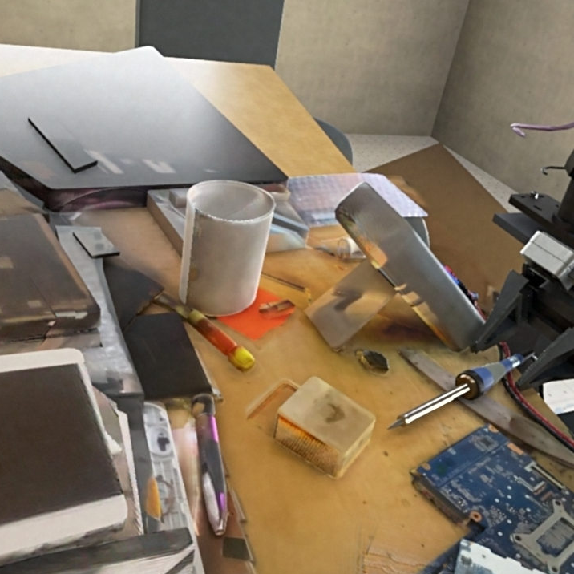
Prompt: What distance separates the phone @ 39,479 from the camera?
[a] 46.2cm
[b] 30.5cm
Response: b

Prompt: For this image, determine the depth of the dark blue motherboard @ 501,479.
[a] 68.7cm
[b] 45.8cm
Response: b

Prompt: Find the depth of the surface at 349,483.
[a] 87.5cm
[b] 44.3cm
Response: b

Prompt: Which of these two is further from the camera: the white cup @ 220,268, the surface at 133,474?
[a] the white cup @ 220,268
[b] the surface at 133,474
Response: a

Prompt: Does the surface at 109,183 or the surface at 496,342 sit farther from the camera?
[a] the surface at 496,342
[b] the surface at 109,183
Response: b

